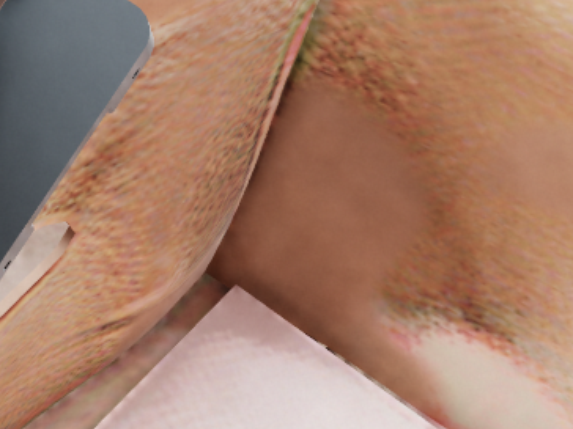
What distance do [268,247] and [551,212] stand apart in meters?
0.131

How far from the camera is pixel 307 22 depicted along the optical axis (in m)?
0.636

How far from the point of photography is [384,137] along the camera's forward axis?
663 mm

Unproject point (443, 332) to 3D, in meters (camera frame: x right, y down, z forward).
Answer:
(0.068, 0.051, 0.714)

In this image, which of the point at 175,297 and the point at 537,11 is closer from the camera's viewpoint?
the point at 537,11

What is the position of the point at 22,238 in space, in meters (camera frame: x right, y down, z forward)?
(-0.051, 0.005, 0.315)

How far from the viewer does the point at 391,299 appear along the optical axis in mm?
716

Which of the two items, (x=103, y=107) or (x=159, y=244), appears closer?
(x=103, y=107)

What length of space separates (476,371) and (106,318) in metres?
0.166

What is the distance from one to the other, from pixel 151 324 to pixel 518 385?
0.529 feet

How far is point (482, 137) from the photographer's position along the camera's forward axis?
2.135 feet

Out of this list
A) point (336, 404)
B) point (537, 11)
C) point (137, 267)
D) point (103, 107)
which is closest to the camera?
point (103, 107)

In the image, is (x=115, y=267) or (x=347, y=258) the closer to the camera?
(x=115, y=267)

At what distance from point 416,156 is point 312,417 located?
12.2cm

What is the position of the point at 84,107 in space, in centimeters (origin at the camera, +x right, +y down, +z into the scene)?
(-3.8, -2.0, 31.1)

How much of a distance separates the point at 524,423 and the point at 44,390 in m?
0.209

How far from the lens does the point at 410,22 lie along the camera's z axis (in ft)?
2.058

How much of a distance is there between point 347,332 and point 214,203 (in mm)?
108

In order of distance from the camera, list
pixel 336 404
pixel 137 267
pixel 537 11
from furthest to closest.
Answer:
pixel 336 404, pixel 137 267, pixel 537 11

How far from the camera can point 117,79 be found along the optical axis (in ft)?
1.021

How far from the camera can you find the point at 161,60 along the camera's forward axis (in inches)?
22.97

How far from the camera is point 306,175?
2.256ft

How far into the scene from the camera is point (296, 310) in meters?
0.744
